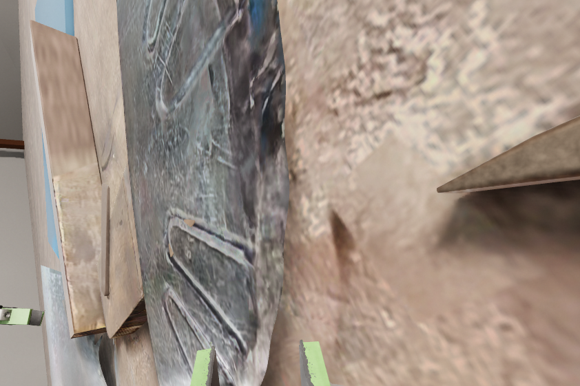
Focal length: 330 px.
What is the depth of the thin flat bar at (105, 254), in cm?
51.6
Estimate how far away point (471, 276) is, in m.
0.139
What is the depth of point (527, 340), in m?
0.125
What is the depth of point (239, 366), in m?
0.228
